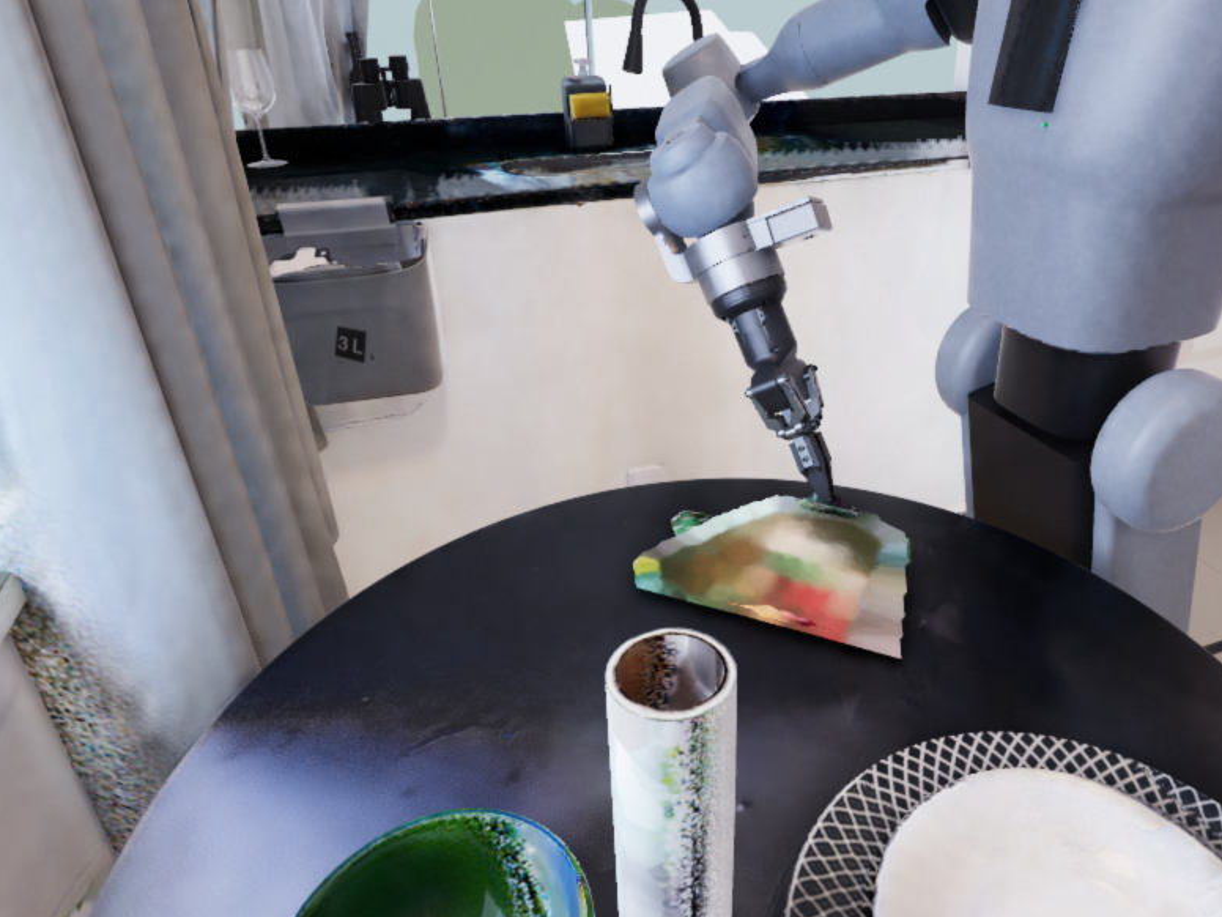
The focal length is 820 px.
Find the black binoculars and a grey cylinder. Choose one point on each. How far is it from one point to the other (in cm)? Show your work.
Black binoculars: pixel (364, 100), depth ≈ 175.4 cm
Grey cylinder: pixel (671, 752), depth ≈ 29.0 cm
Gap across the image ≈ 102.8 cm
Depth gap = 175.4 - 29.0 = 146.4 cm
Distance = sqrt(gap across the image^2 + depth gap^2) = sqrt(102.8^2 + 146.4^2) = 178.9 cm
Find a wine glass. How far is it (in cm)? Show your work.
Pixel: (254, 79)
Opposite edges: (247, 49), (264, 166)
Size in pixels = sqrt((264 - 247)^2 + (166 - 49)^2) = 118 px
True size ≈ 21.4 cm
Distance = focal length * true size / size in pixels = 820 * 21.4 / 118 = 148.7 cm
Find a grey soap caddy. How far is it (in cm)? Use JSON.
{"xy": [589, 131], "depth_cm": 175.8}
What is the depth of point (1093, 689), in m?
0.56
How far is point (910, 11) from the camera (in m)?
0.81
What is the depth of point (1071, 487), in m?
0.73
